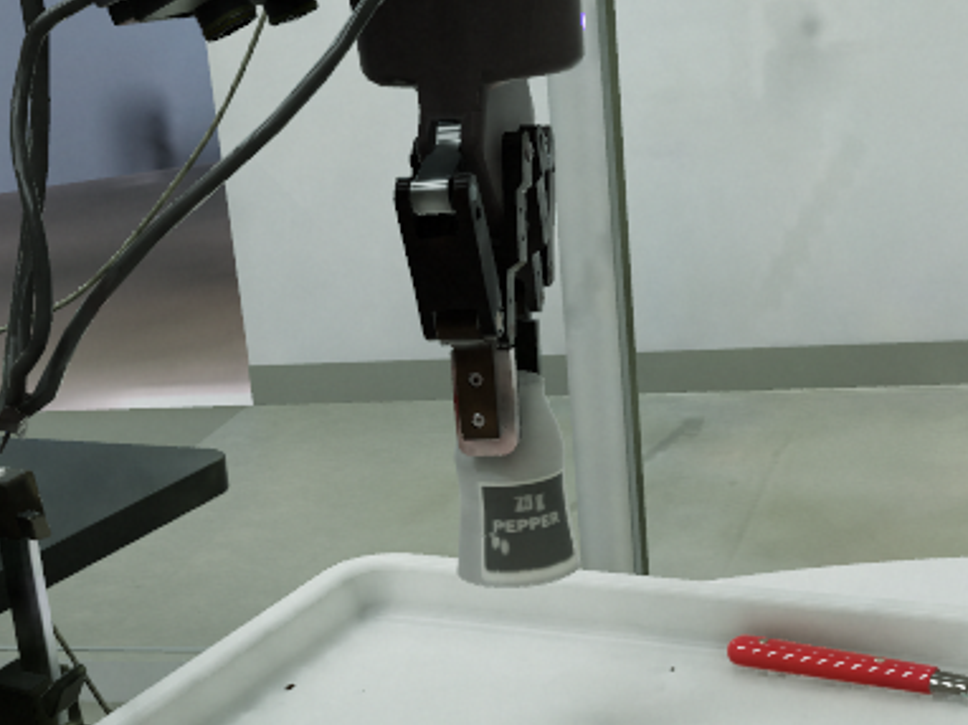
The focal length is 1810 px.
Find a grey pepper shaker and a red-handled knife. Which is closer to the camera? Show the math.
Grey pepper shaker: at (525, 533), depth ≈ 63.2 cm
Red-handled knife: at (926, 675), depth ≈ 70.1 cm
Comparison: 63.2 < 70.1
Closer: grey pepper shaker
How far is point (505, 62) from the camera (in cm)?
57.1
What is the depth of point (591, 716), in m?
0.714
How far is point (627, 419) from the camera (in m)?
2.355
